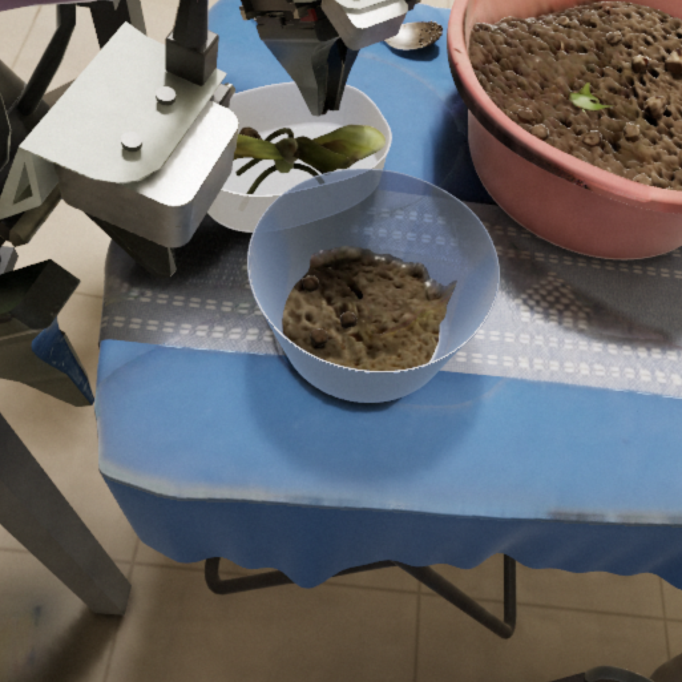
Next, the distance between the blue bowl near x=360, y=263 and point x=347, y=496.
18.8cm
How far from the camera would you say point x=432, y=23 is?
76.3cm
Give me the range from the camera to the green plant near x=354, y=145.
61.5cm
Does the blue bowl near x=360, y=263 lie beyond 90cm of the camera?
no
